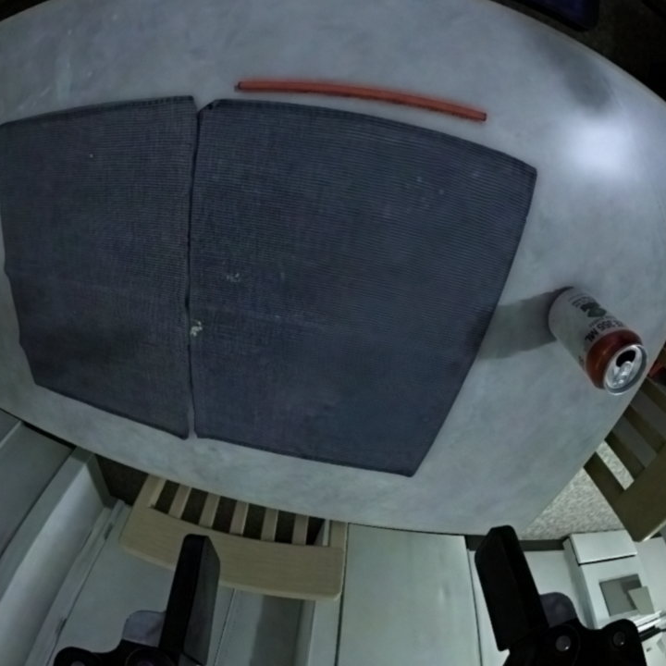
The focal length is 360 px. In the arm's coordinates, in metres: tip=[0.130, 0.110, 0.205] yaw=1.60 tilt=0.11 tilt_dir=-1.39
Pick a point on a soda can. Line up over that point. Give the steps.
Soda can: pixel (598, 348)
Going straight down, the gripper lands at: (359, 263)
Error right in the image ≈ 0.220 m
Error up in the image ≈ -0.024 m
Image right, in the arm's axes = (cos(yaw), sin(yaw)) = (cos(1.60), sin(1.60)) = (-0.029, 1.000)
Image up, in the arm's axes = (-sin(yaw), cos(yaw)) = (-1.000, -0.029)
Move = error right * image right + error up * image up = 0.220 * (-0.029, 1.000) + (-0.024) * (-1.000, -0.029) = (0.018, 0.221) m
Target = tip + move = (0.130, 0.110) + (0.018, 0.221) = (0.148, 0.331) m
Length of the move = sqrt(0.018^2 + 0.221^2) = 0.222 m
Lined up already (within 0.02 m)? 0.222 >= 0.02, so no
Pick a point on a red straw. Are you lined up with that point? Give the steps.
Red straw: pixel (452, 108)
Going straight down, the gripper lands at: (359, 263)
Error right in the image ≈ 0.082 m
Error up in the image ≈ 0.158 m
Image right, in the arm's axes = (cos(yaw), sin(yaw)) = (cos(1.60), sin(1.60)) = (-0.029, 1.000)
Image up, in the arm's axes = (-sin(yaw), cos(yaw)) = (-1.000, -0.029)
Move = error right * image right + error up * image up = 0.082 * (-0.029, 1.000) + 0.158 * (-1.000, -0.029) = (-0.160, 0.077) m
Target = tip + move = (0.130, 0.110) + (-0.160, 0.077) = (-0.030, 0.187) m
Length of the move = sqrt((-0.160)^2 + 0.077^2) = 0.178 m
Lined up (within 0.02 m)? 0.178 >= 0.02, so no
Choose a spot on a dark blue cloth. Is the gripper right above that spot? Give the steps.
Dark blue cloth: pixel (386, 230)
Going straight down, the gripper lands at: (359, 263)
Error right in the image ≈ 0.025 m
Error up in the image ≈ 0.035 m
Image right, in the arm's axes = (cos(yaw), sin(yaw)) = (cos(1.60), sin(1.60)) = (-0.029, 1.000)
Image up, in the arm's axes = (-sin(yaw), cos(yaw)) = (-1.000, -0.029)
Move = error right * image right + error up * image up = 0.025 * (-0.029, 1.000) + 0.035 * (-1.000, -0.029) = (-0.036, 0.024) m
Target = tip + move = (0.130, 0.110) + (-0.036, 0.024) = (0.094, 0.134) m
Length of the move = sqrt((-0.036)^2 + 0.024^2) = 0.043 m
Lined up (within 0.02 m)? 0.043 >= 0.02, so no
